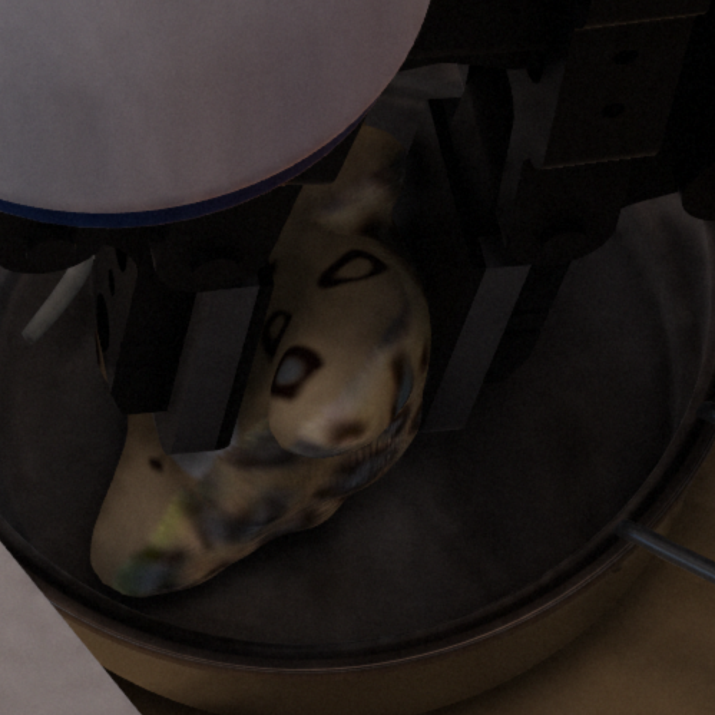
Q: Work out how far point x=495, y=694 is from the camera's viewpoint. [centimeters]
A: 47.5
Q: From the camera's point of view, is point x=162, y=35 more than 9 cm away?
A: yes
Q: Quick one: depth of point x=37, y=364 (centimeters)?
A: 49.6
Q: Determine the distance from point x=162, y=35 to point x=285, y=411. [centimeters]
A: 22.8
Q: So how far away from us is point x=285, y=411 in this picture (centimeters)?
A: 44.2
